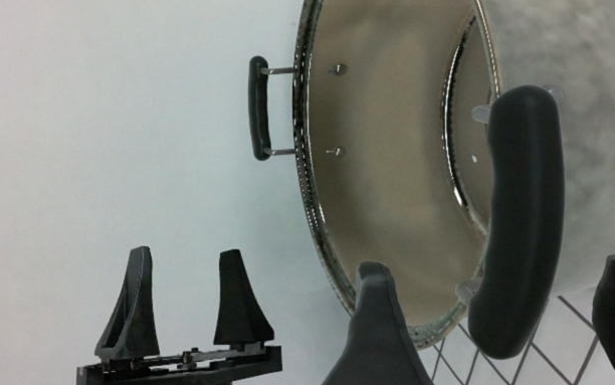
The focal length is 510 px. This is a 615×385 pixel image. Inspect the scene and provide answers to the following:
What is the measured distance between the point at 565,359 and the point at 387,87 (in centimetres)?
22.0

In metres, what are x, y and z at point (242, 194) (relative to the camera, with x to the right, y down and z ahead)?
(-0.064, 0.002, 0.499)

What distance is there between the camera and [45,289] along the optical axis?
47.3 centimetres

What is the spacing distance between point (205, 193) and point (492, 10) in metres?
0.35

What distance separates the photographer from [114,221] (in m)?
0.47

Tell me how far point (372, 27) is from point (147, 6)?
0.18m

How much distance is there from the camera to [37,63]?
1.269ft

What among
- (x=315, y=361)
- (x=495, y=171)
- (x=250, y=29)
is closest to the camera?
(x=495, y=171)

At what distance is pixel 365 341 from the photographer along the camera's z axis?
0.08m

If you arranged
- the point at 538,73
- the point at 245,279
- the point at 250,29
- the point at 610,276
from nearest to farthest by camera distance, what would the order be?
the point at 610,276 < the point at 538,73 < the point at 245,279 < the point at 250,29

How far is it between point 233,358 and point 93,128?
0.22 metres

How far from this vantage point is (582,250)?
220mm

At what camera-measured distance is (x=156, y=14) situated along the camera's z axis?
1.312ft

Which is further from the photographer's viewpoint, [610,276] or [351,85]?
[351,85]

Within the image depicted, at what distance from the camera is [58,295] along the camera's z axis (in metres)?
0.48

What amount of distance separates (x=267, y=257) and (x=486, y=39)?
1.331 feet

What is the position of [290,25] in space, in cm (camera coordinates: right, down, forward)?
(-1.5, -14.5, 44.0)

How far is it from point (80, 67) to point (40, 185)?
0.11m

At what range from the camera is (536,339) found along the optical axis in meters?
0.35

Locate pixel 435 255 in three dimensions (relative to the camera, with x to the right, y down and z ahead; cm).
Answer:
(9.0, 4.5, 36.0)

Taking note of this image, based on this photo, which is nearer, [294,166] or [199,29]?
[199,29]

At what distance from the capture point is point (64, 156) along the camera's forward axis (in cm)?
42.5

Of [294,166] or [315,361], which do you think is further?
[315,361]
